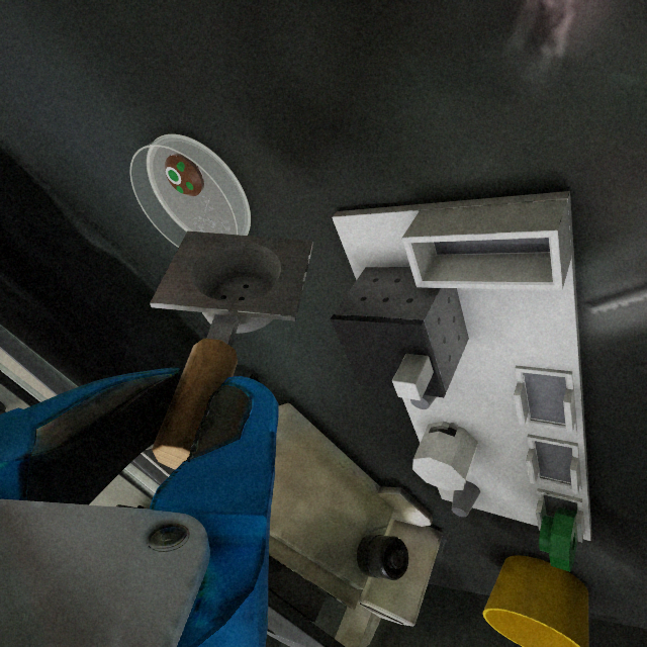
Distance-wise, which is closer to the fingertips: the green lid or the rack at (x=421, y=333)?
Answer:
The rack
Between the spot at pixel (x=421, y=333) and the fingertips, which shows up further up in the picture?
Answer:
The spot at pixel (x=421, y=333)
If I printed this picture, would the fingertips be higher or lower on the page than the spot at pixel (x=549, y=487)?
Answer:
Higher
